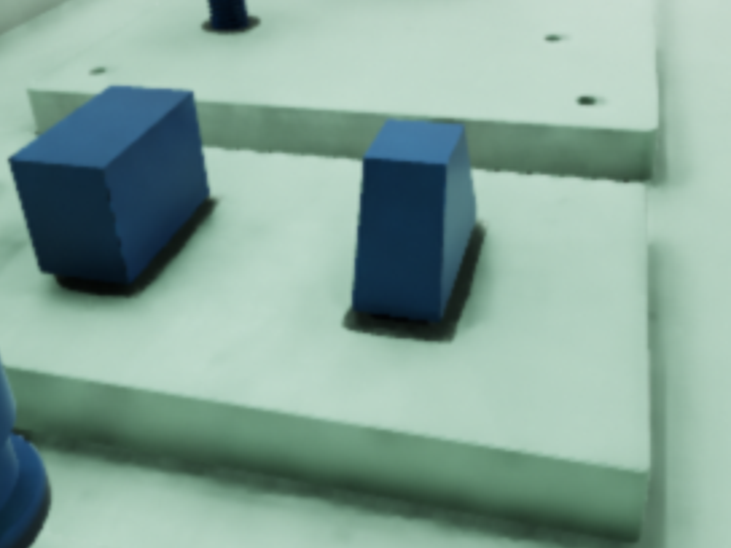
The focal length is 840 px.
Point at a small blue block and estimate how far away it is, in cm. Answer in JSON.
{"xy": [111, 173], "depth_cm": 9.0}
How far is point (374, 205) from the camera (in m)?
0.086
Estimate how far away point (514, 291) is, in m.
0.092
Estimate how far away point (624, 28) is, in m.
0.165
